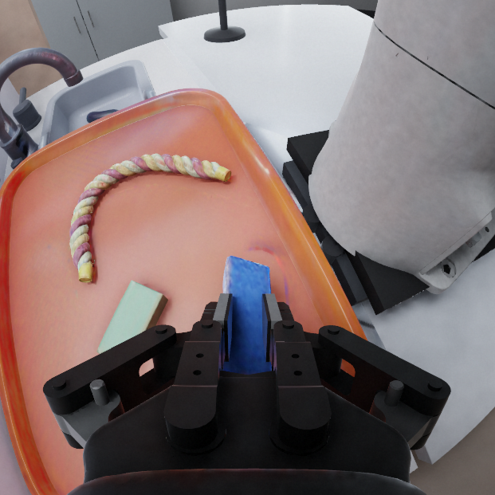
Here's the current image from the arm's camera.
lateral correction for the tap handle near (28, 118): left
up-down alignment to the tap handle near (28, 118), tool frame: 0.204 m up
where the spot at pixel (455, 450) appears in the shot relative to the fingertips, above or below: below
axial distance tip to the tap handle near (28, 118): 0.206 m
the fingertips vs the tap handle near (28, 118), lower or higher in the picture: lower
